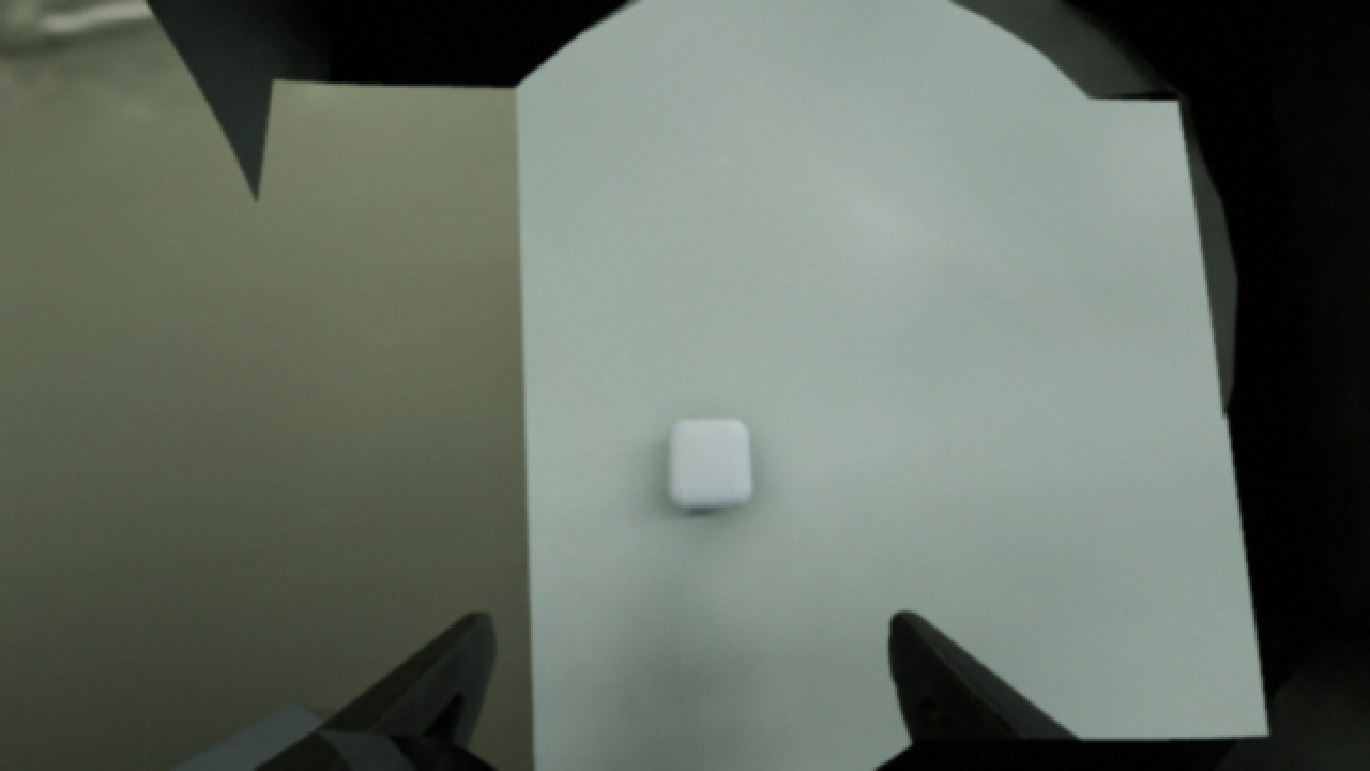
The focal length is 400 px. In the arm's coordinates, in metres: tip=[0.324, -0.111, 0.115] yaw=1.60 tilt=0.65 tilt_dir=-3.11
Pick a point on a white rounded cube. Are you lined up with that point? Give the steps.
White rounded cube: pixel (703, 480)
Going straight down, the gripper lands at: (687, 575)
Offset right in the picture: about 0.005 m
Offset up in the picture: about 0.037 m
Picture right, in the arm's axes = (cos(yaw), sin(yaw)) = (cos(1.60), sin(1.60)) = (-0.029, 1.000)
Picture up, in the arm's axes = (-sin(yaw), cos(yaw)) = (-1.000, -0.029)
Move = offset right * picture right + offset up * picture up = 0.005 * (-0.029, 1.000) + 0.037 * (-1.000, -0.029) = (-0.037, 0.004) m
Target = tip + move = (0.324, -0.111) + (-0.037, 0.004) = (0.287, -0.107) m
Length of the move = sqrt((-0.037)^2 + 0.004^2) = 0.037 m
Lined up (within 0.02 m)? 0.037 >= 0.02, so no
